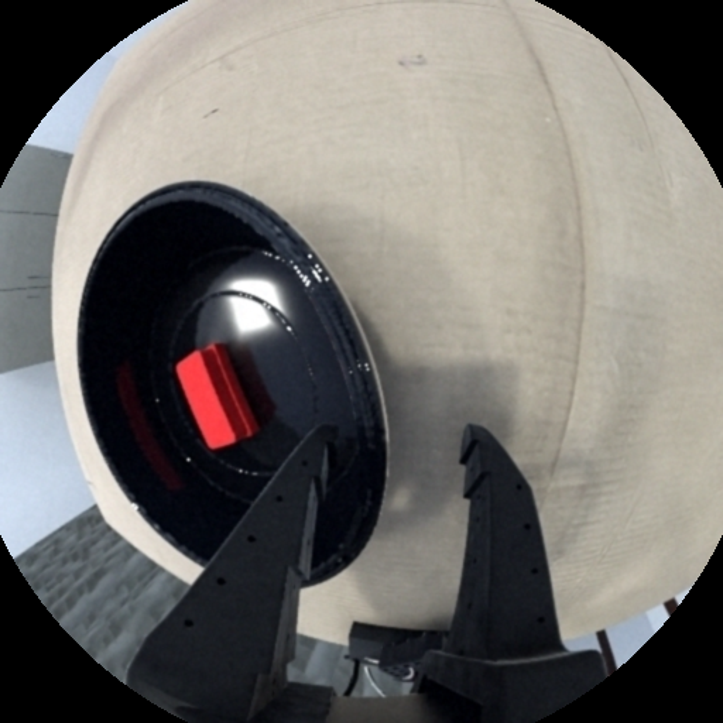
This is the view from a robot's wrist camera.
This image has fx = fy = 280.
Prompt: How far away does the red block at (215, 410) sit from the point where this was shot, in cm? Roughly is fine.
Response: Close to 9 centimetres.

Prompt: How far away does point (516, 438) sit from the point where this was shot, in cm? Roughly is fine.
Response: Close to 9 centimetres.

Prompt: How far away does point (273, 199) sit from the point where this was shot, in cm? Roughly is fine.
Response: Close to 9 centimetres.

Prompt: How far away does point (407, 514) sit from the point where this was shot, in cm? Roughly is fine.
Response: Close to 10 centimetres.

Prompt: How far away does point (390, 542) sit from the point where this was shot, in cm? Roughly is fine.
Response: Close to 11 centimetres.

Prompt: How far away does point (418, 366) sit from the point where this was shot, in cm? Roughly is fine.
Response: Close to 9 centimetres.

